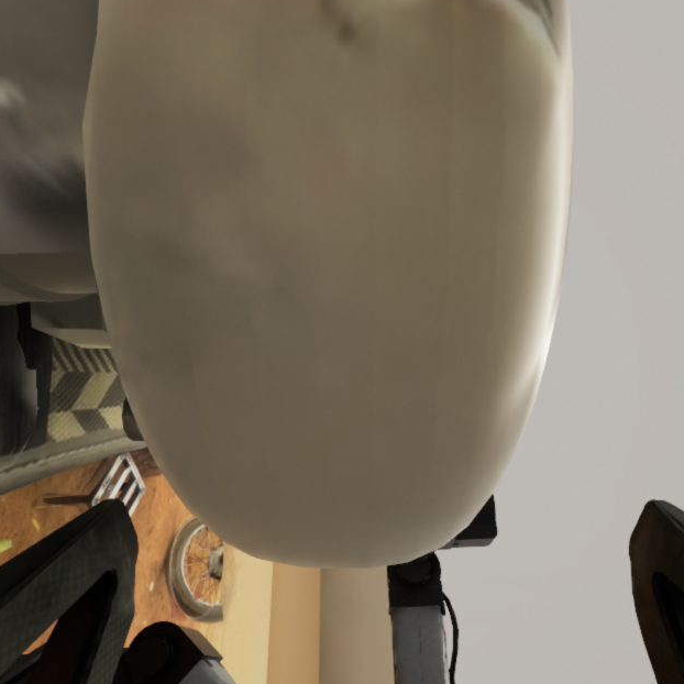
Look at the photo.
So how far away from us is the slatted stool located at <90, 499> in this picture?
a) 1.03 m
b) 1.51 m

b

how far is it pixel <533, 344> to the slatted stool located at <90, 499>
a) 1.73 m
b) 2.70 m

a

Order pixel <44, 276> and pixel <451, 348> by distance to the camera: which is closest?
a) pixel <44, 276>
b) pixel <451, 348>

b

